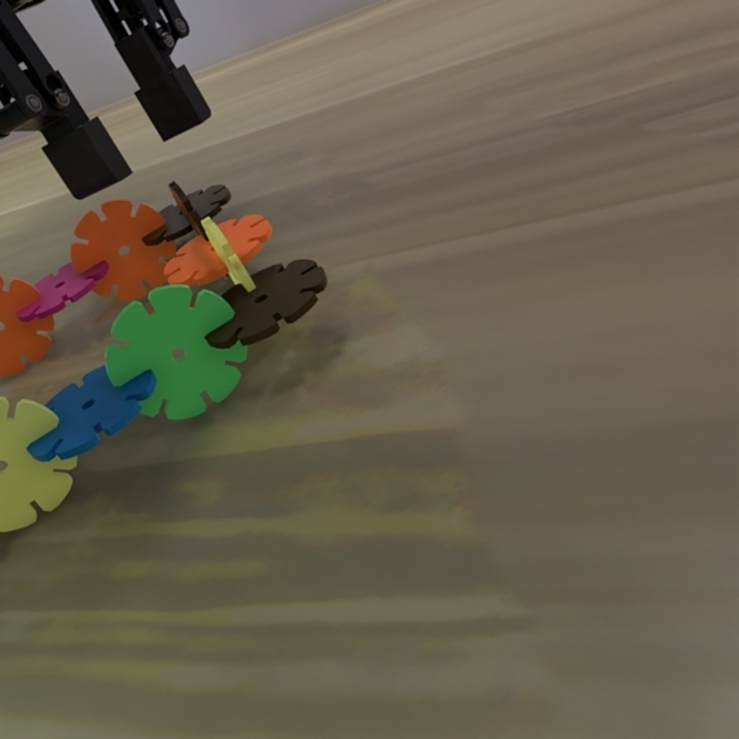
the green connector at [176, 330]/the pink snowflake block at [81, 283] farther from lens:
The pink snowflake block.
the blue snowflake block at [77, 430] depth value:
191 mm.
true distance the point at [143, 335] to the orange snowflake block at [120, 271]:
91 mm.
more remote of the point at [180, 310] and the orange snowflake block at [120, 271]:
The orange snowflake block at [120, 271].
